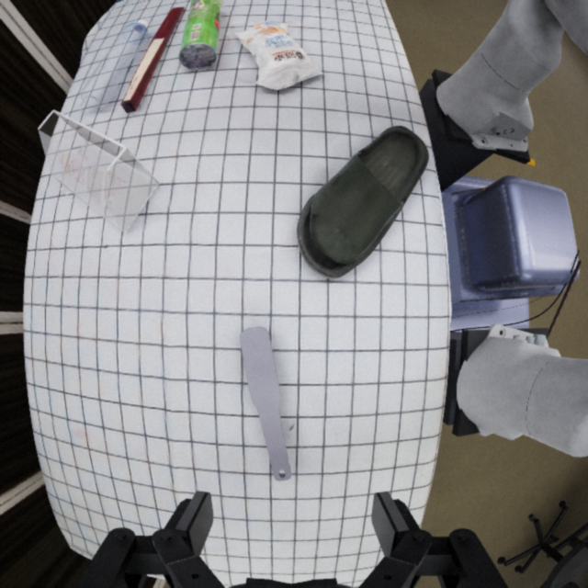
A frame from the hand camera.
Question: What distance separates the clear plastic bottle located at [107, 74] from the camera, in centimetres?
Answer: Around 36.0 cm.

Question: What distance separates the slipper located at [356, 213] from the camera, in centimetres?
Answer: Around 35.6 cm.

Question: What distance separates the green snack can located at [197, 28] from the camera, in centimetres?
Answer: Around 35.5 cm.

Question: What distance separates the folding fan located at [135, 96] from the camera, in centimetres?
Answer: Around 38.8 cm.

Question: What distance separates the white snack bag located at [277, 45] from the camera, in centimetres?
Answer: Around 38.8 cm.

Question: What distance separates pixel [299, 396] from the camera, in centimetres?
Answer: Around 39.6 cm.

